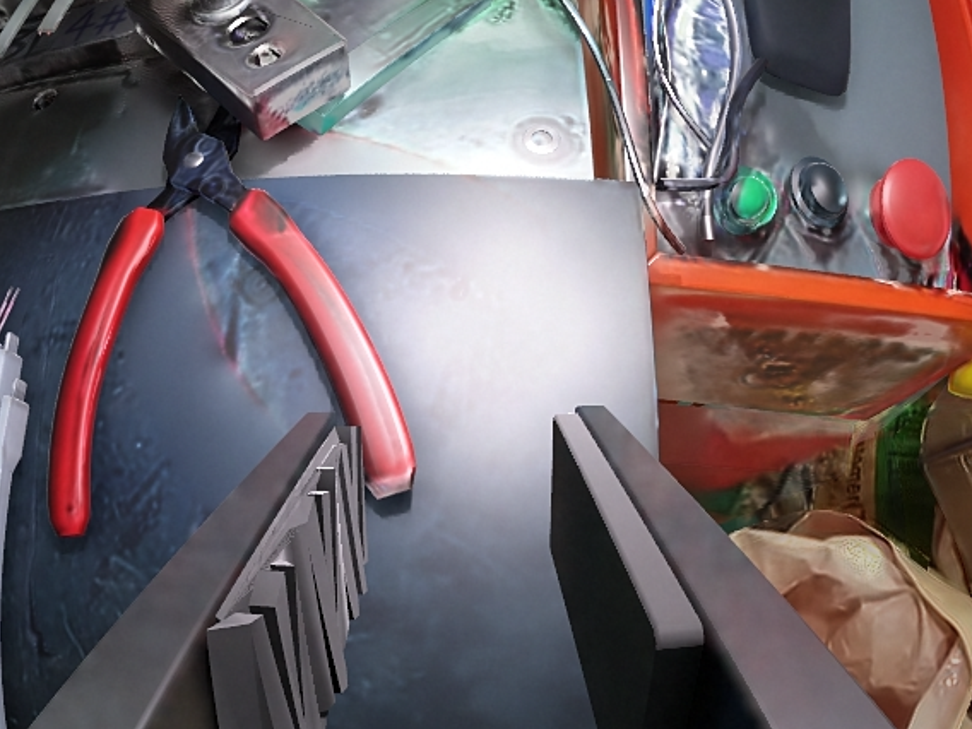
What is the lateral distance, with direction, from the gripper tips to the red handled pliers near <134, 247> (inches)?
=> Best guess: 4.0 in to the left.
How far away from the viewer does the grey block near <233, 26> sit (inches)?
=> Depth: 6.9 in.
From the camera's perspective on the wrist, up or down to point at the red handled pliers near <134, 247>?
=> Should be up.
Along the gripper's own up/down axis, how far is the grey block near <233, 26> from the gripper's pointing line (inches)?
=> The grey block near <233, 26> is 4.1 in up.
